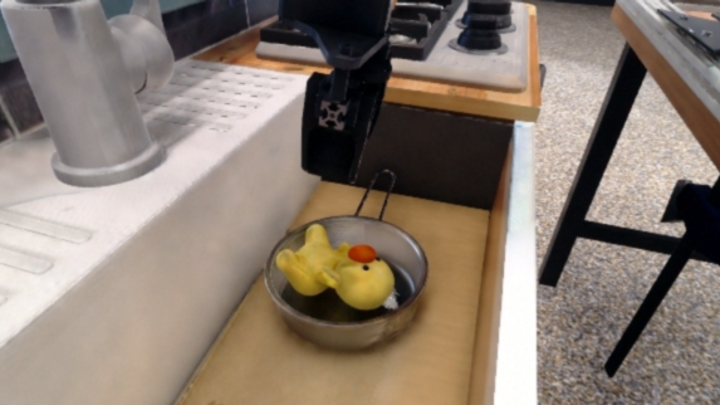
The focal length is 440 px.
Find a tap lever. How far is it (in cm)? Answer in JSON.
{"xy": [162, 66], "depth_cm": 22.1}
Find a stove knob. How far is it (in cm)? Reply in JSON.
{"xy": [479, 39], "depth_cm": 35.3}
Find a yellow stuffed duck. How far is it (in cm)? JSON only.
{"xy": [360, 268], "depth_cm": 25.6}
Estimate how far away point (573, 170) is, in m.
1.32
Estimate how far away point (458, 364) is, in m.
0.24
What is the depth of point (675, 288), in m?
0.93
